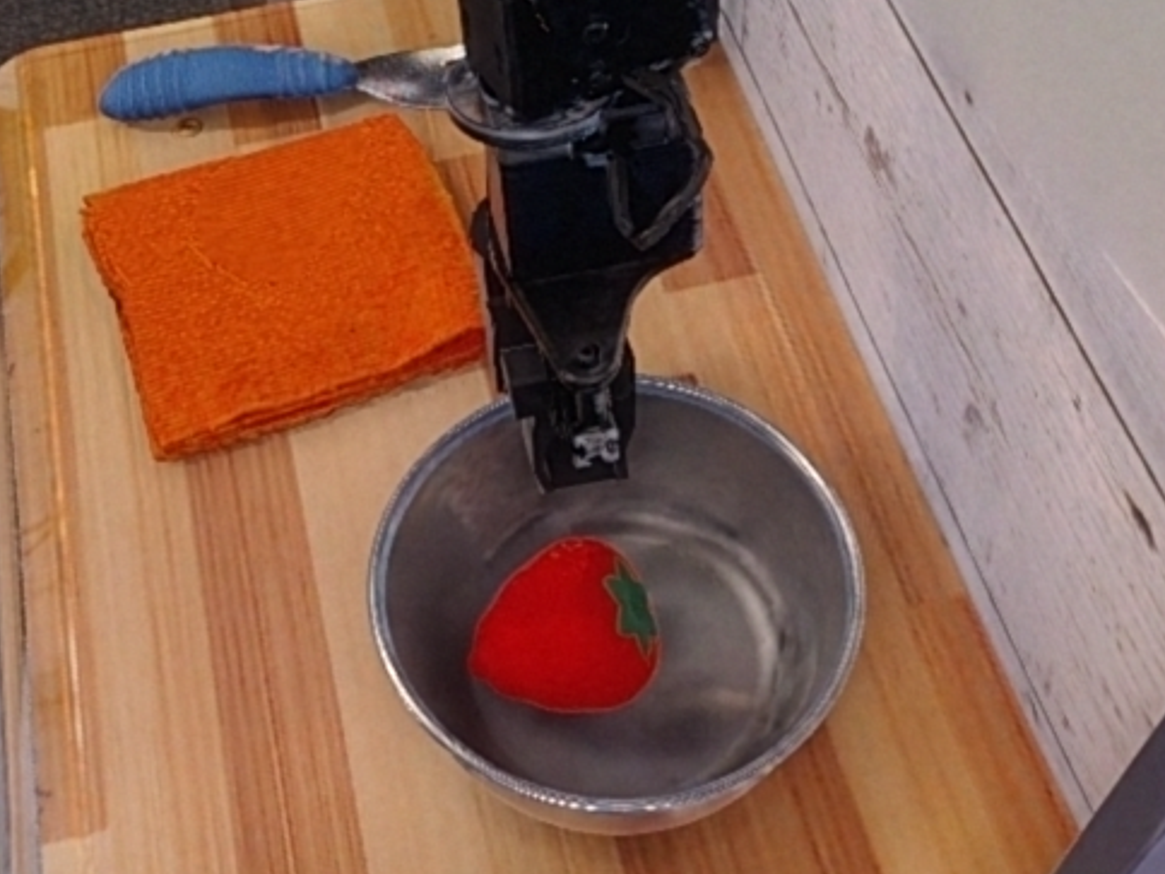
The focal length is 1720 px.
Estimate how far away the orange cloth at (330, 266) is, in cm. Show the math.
True size ≈ 10.6 cm
Edge pixels: (122, 332), (464, 225)
Size in the image = √((464 − 122)² + (332 − 225)²) = 358 px
Distance = focal length × true size ÷ size in the image = 1720 × 10.6 ÷ 358 = 50.9 cm
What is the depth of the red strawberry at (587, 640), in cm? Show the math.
True size ≈ 4.2 cm
Edge pixels: (504, 585), (649, 681)
Size in the image = √((649 − 504)² + (681 − 585)²) = 174 px
Distance = focal length × true size ÷ size in the image = 1720 × 4.2 ÷ 174 = 41.5 cm
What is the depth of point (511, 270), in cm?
39.3
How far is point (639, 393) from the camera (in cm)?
44.0
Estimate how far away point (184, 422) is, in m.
0.48
